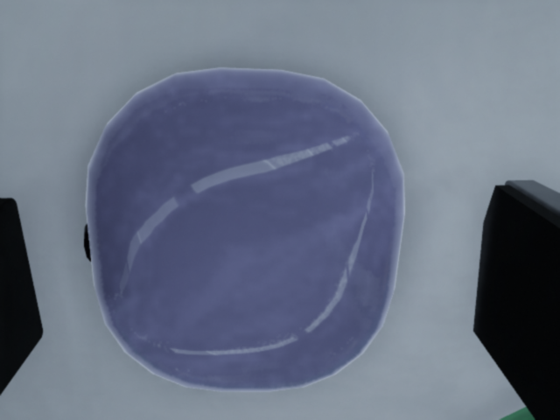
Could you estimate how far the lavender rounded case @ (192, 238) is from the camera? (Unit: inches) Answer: The depth is 2.7 in.
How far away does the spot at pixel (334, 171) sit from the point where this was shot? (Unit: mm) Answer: Its depth is about 67 mm.
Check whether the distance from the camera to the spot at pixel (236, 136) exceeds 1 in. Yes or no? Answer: Yes
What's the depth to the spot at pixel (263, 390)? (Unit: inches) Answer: Approximately 3.3 in.
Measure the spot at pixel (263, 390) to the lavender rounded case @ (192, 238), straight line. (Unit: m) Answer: That's roughly 0.032 m.
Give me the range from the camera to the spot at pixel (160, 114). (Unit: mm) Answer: 66 mm from the camera.
